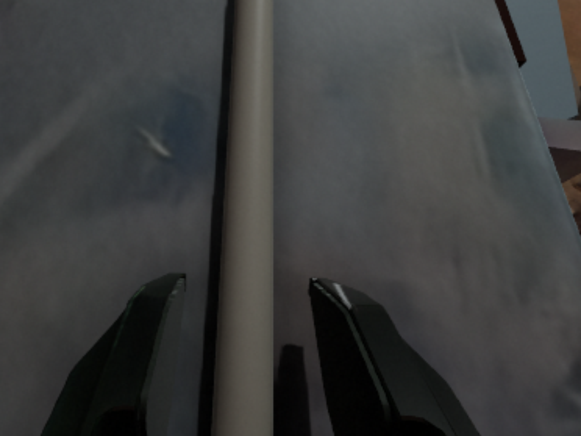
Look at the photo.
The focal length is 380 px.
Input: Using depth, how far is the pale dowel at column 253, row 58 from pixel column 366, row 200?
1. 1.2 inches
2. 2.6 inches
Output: 2
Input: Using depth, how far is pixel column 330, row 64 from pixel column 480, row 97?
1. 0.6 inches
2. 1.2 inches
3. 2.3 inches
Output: 3
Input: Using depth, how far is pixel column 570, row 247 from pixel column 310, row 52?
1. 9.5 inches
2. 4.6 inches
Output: 2
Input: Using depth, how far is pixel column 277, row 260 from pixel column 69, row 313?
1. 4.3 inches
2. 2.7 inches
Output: 2
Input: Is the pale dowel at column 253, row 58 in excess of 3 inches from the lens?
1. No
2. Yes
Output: 2
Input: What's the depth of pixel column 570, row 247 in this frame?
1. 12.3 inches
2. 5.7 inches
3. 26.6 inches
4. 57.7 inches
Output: 2
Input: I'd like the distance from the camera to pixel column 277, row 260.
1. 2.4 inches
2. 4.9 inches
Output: 2
